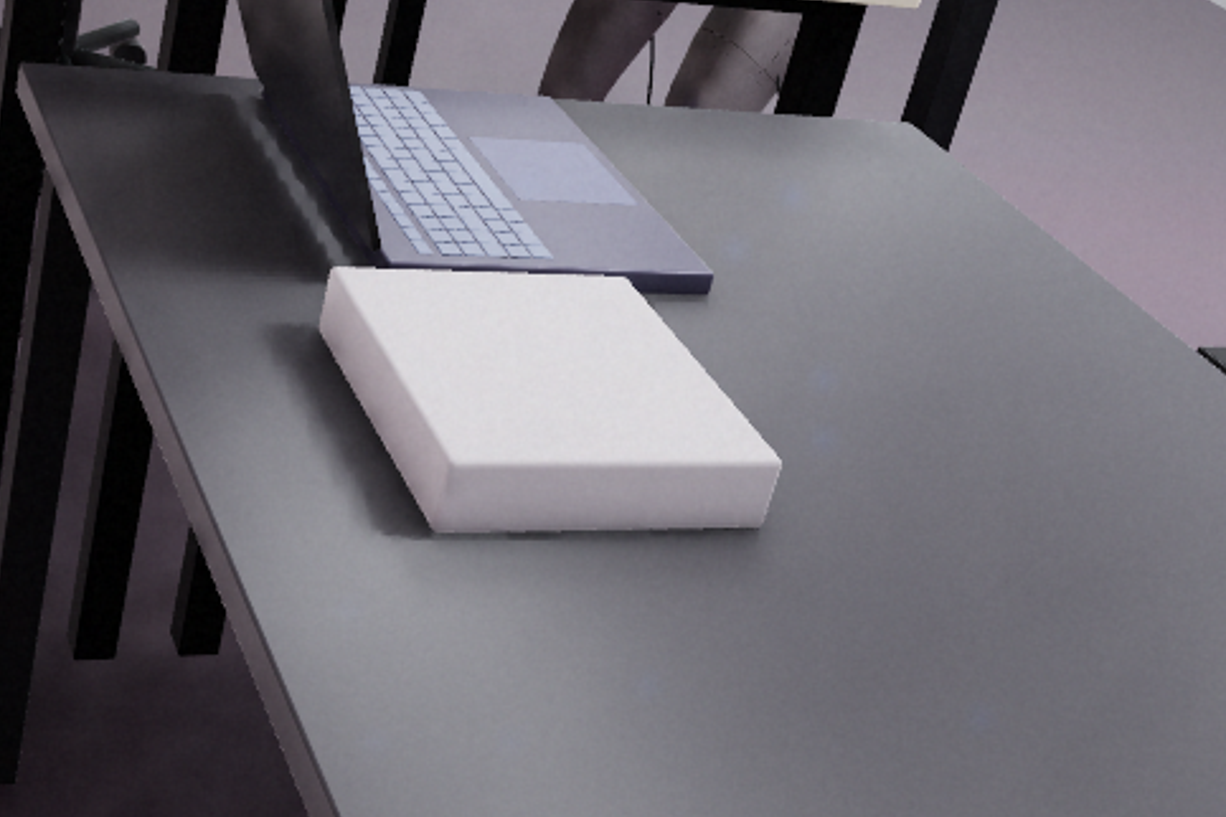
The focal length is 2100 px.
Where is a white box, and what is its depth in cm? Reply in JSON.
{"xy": [577, 419], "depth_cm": 114.8}
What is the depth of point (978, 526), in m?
1.228
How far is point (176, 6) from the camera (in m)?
1.676
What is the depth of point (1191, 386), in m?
1.473
